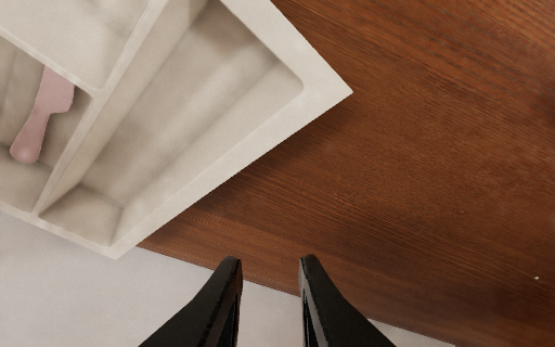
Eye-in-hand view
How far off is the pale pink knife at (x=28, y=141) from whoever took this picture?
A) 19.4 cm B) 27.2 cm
B
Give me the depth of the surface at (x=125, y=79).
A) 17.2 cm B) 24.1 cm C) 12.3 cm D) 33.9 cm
A
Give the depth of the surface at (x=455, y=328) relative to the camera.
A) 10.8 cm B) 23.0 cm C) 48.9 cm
C
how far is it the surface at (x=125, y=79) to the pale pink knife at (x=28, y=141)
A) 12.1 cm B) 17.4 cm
B
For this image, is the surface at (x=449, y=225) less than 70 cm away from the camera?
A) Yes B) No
A
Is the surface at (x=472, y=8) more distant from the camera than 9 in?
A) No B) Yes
A
